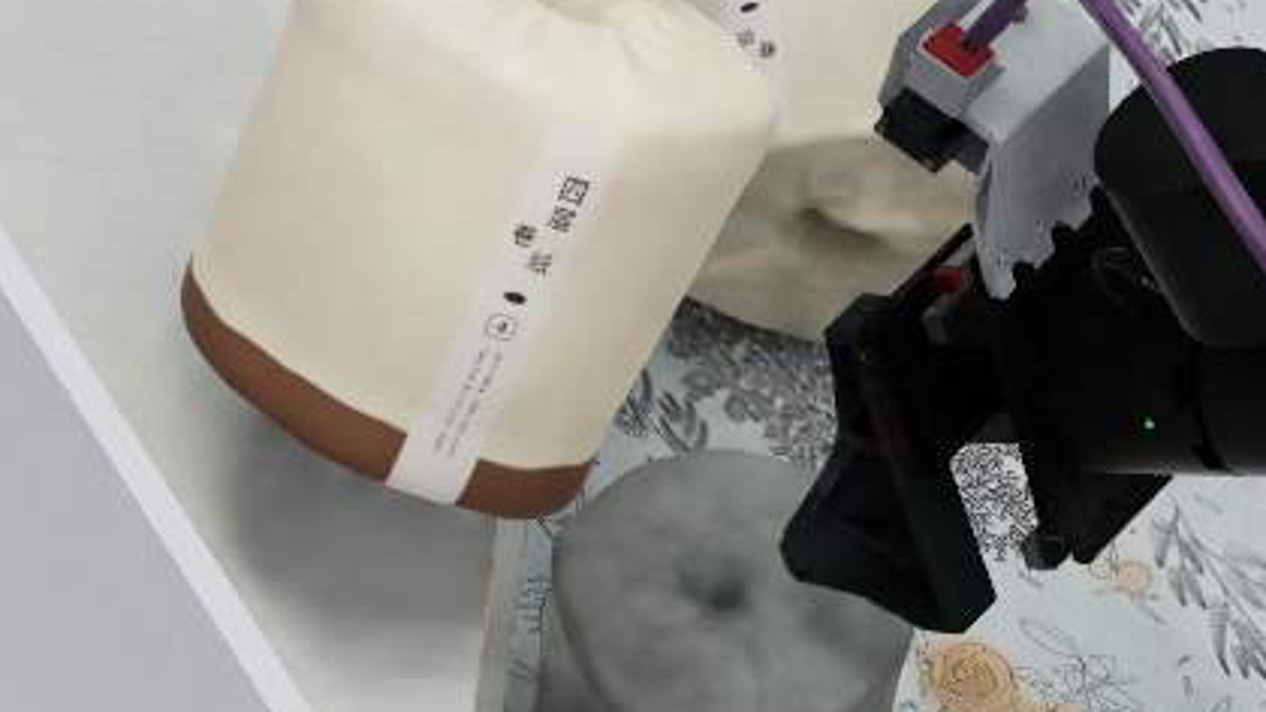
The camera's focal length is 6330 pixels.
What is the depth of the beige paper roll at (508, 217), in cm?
150.9
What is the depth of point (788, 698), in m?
1.86
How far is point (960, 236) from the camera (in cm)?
176.3
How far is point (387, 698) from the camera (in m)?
1.57
